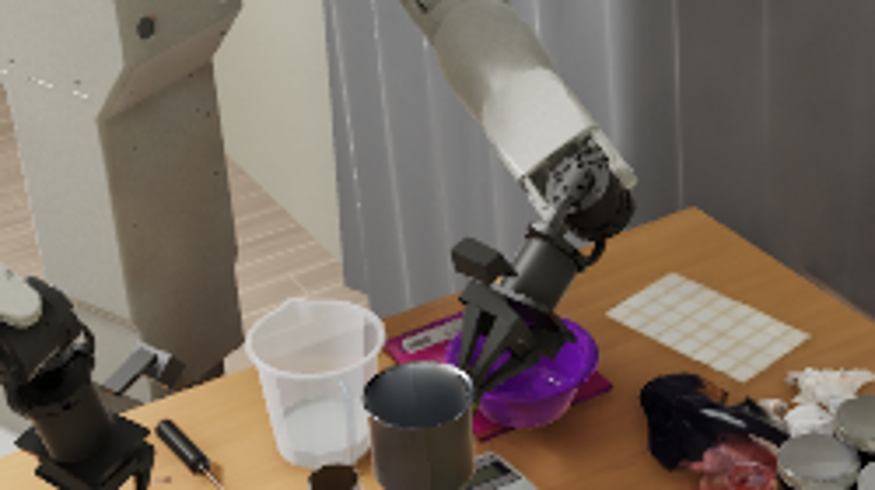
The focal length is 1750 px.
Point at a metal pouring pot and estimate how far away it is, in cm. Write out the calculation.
Location: (439, 456)
Endpoints: (371, 430), (472, 430)
Size in pixels = 472 - 371 = 101 px
Real size: about 8.9 cm
Depth = focal length * real size / size in pixels = 1750 * 8.9 / 101 = 154.2 cm
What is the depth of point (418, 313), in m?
2.05
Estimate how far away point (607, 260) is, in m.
2.12
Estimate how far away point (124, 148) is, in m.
1.92
